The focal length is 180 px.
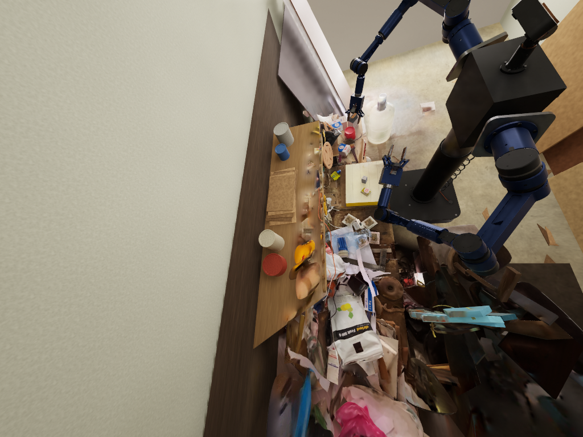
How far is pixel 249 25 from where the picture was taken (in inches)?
39.12

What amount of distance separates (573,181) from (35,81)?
9.513 ft

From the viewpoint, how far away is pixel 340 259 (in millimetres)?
1048

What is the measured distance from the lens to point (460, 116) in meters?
0.829

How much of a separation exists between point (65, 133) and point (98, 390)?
0.462m

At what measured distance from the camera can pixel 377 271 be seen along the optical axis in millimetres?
1021

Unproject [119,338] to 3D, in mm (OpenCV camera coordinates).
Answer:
(-346, 241, 365)

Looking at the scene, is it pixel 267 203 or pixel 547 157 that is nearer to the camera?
pixel 267 203

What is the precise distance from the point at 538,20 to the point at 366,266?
103.2 centimetres

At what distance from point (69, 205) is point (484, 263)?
102.4 cm

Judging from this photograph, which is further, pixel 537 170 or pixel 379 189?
pixel 379 189

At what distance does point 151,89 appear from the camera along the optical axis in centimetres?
46.1

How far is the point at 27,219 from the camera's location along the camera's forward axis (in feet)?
0.891

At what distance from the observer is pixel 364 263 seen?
106.9cm

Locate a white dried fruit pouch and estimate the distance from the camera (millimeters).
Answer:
(350, 314), 943 millimeters

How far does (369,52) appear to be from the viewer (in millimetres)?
1067

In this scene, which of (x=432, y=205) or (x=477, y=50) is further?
(x=432, y=205)

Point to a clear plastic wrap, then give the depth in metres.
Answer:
[352,240], 1.094 metres

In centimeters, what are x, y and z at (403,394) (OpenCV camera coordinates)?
(49.5, 77.8, 80.5)
